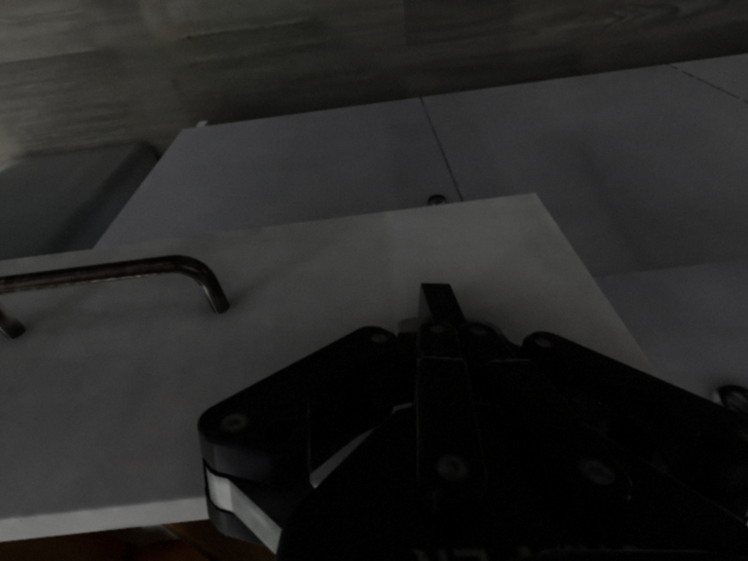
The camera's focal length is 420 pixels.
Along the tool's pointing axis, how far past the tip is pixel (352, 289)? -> ~2.9 cm
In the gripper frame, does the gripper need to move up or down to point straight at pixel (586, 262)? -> down
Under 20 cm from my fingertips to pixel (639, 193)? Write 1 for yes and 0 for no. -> 0
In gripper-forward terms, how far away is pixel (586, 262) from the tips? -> ~20.1 cm
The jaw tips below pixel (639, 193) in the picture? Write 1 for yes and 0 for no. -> 1
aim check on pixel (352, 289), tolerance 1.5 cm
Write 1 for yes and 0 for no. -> 0
